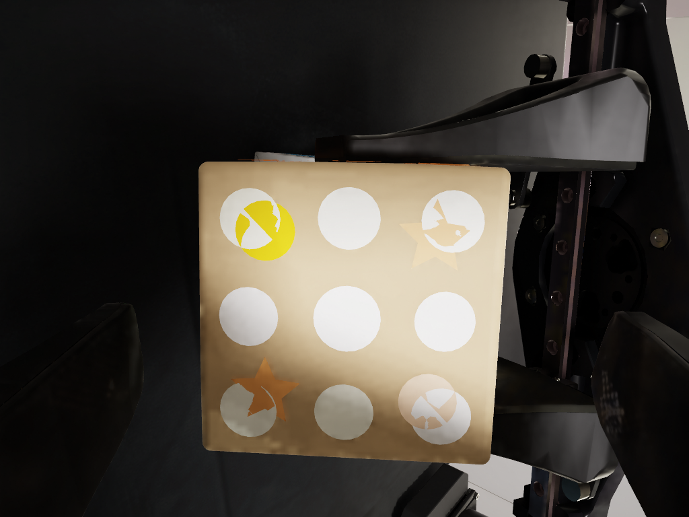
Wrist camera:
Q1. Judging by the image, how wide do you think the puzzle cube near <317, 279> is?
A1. 55mm

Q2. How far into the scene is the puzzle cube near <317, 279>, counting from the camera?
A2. 102mm

